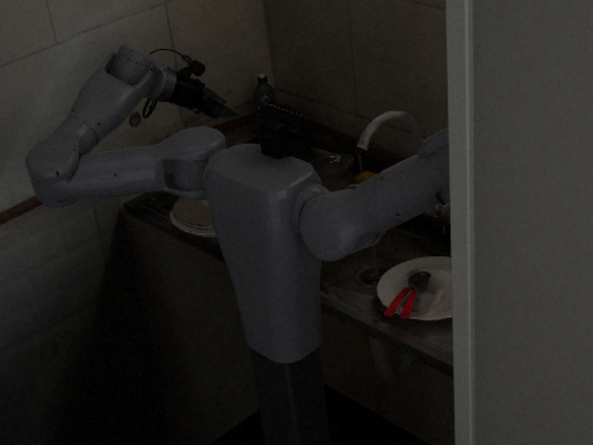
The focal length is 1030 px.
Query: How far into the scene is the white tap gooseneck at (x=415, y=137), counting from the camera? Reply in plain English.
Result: In camera coordinates, the white tap gooseneck at (x=415, y=137) has a depth of 2.35 meters.
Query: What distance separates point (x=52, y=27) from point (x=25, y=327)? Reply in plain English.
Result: A string stretched from point (x=52, y=27) to point (x=25, y=327) would measure 0.73 meters.
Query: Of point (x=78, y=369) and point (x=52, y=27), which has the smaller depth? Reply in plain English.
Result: Between point (x=78, y=369) and point (x=52, y=27), the lens is nearest to point (x=52, y=27).
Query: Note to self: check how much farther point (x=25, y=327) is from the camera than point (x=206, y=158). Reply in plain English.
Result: Subtracting the depth of point (x=206, y=158) from that of point (x=25, y=327) gives 0.53 meters.
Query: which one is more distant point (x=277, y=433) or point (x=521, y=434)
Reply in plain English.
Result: Of point (x=277, y=433) and point (x=521, y=434), the one sitting further away is point (x=277, y=433).
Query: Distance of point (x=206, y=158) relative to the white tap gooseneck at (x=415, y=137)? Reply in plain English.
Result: The actual distance between the white tap gooseneck at (x=415, y=137) and point (x=206, y=158) is close to 0.56 meters.
